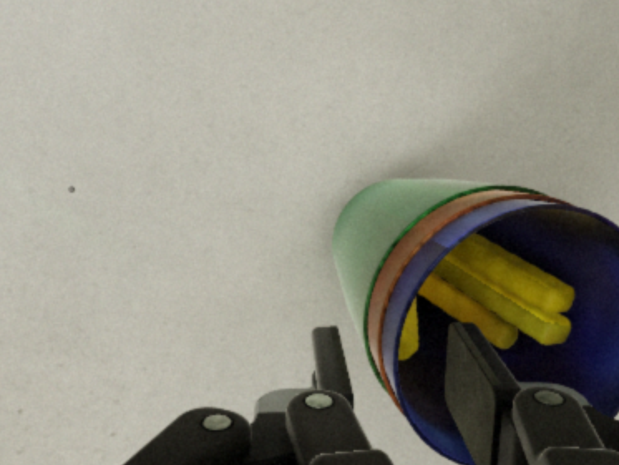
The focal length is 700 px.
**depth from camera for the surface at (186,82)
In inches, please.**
Approximately 10.1 inches.

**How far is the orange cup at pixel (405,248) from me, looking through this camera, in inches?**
Approximately 7.7 inches.

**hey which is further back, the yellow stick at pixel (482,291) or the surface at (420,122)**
The surface at (420,122).

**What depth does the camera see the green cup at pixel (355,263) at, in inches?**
Approximately 8.9 inches.

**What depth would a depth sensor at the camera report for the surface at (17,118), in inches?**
Approximately 9.7 inches.

